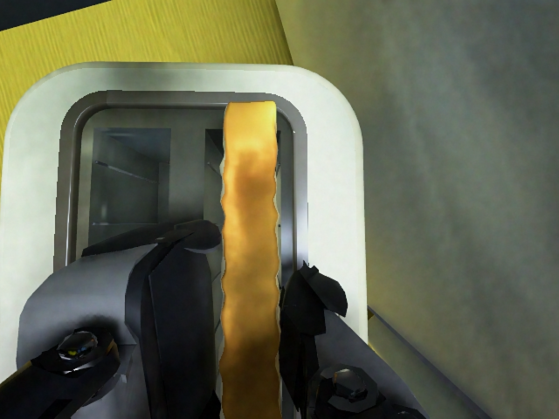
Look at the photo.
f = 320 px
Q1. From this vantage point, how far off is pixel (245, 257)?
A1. 7.9 cm

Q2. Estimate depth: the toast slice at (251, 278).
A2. 7.9 cm

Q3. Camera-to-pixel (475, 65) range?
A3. 7.2 cm

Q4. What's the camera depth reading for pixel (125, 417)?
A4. 4.9 cm

